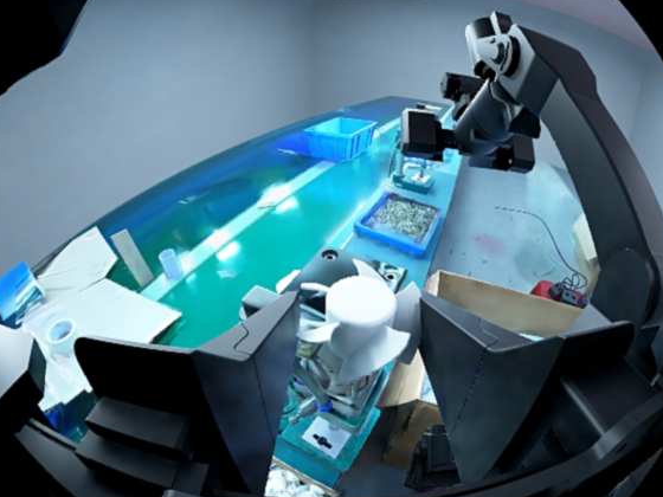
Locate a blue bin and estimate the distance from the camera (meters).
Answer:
(352, 136), 1.373 meters

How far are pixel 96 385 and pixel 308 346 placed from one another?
0.463 feet

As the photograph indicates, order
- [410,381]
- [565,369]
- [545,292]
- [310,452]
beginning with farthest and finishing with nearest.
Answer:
[545,292]
[410,381]
[310,452]
[565,369]

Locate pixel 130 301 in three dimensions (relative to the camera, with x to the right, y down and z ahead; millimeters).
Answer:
(-525, 132, 623)

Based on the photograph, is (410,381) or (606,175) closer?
(606,175)

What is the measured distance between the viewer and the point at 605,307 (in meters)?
0.092

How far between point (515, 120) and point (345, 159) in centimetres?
133.4

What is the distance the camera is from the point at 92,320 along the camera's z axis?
0.533 metres

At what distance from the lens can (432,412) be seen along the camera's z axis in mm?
455

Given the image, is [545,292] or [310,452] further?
[545,292]

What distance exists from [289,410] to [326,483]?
0.459 feet

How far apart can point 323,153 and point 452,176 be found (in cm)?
69.0

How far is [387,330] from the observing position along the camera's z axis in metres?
0.085

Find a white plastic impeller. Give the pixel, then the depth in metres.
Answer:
(362,321), 0.085 metres

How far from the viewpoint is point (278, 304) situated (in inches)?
3.58

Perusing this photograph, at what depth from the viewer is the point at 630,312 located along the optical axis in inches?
2.95

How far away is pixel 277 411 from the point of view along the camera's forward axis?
74 millimetres

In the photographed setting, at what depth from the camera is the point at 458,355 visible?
70 mm

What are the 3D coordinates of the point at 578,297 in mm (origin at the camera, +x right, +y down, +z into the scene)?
(1188, 220, 1023)
